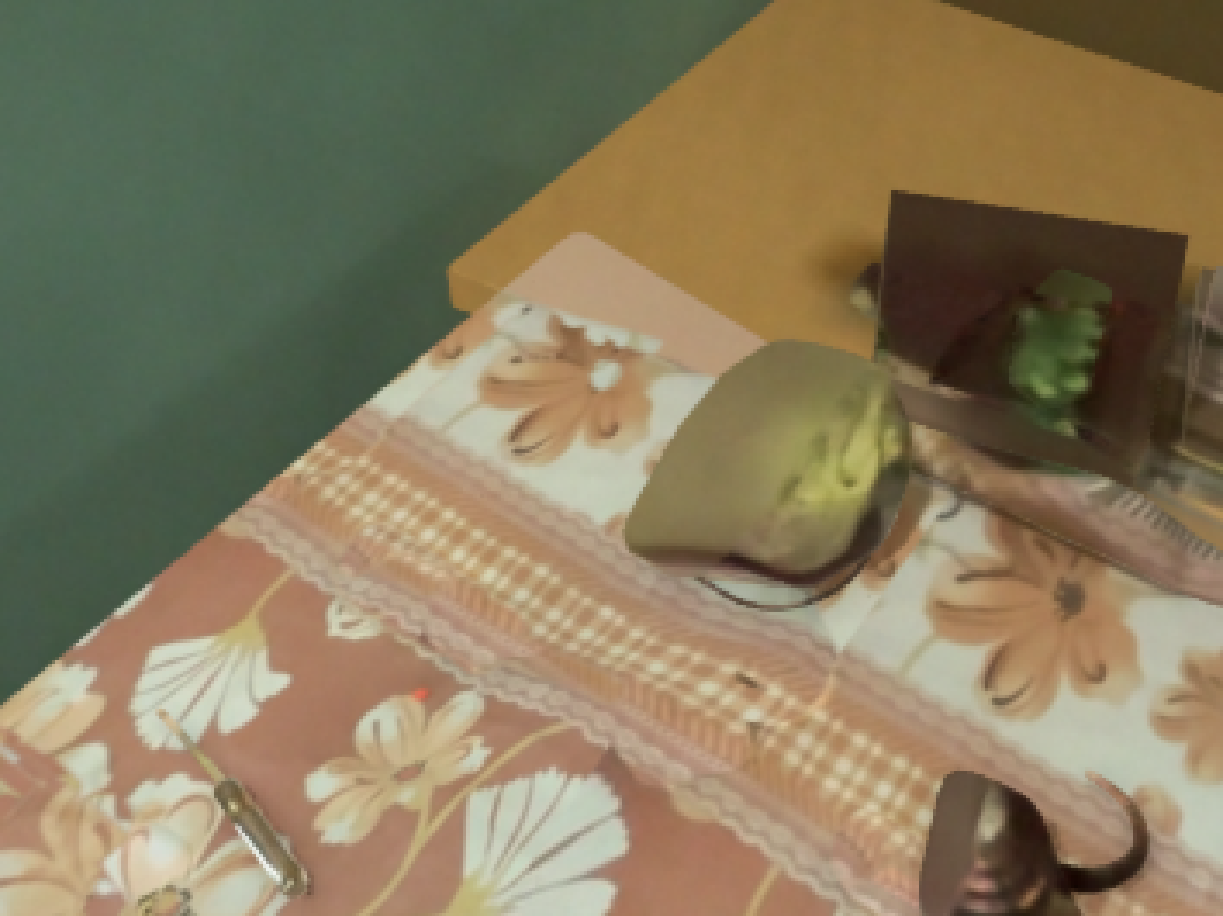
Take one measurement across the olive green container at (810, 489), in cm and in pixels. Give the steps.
True size: about 11.7 cm
Opposite edges: (680, 424), (890, 529)
Size in pixels = sqrt((890 - 680)^2 + (529 - 424)^2) = 235 px
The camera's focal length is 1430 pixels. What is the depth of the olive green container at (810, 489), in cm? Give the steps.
Distance from the camera = focal length * true size / size in pixels = 1430 * 11.7 / 235 = 71.2 cm
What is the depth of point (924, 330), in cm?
111.7
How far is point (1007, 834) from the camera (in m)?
0.58
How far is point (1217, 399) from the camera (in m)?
1.11
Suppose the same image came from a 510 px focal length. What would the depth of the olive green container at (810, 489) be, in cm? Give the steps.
Distance from the camera = focal length * true size / size in pixels = 510 * 11.7 / 235 = 25.4 cm
